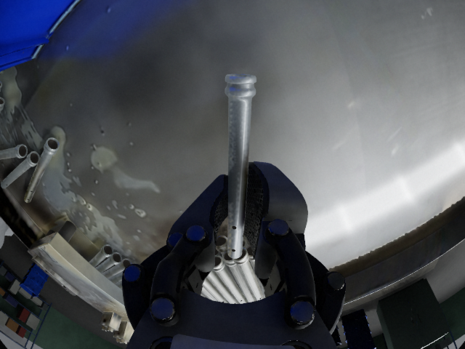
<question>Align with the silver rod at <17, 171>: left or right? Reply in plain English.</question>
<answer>Left, judging by the image.</answer>
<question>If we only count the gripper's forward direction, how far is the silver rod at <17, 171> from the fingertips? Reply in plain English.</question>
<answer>1.7 centimeters forward.</answer>
